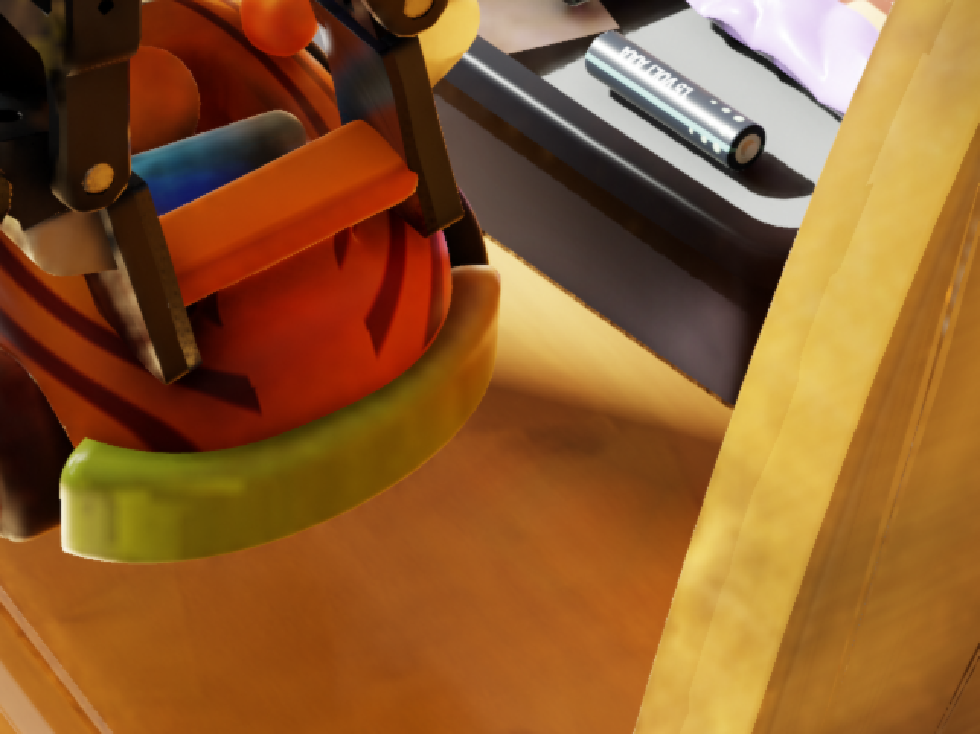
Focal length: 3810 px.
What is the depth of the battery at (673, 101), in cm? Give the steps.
Real size ≈ 1.0 cm
Edges: (661, 121), (689, 79)
Size in the image = sqrt((689 - 661)^2 + (121 - 79)^2) = 50 px
Distance = focal length * real size / size in the image = 3810 * 1.0 / 50 = 76.2 cm
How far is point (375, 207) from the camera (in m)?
0.58
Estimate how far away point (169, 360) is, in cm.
57.6
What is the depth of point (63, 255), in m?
0.56
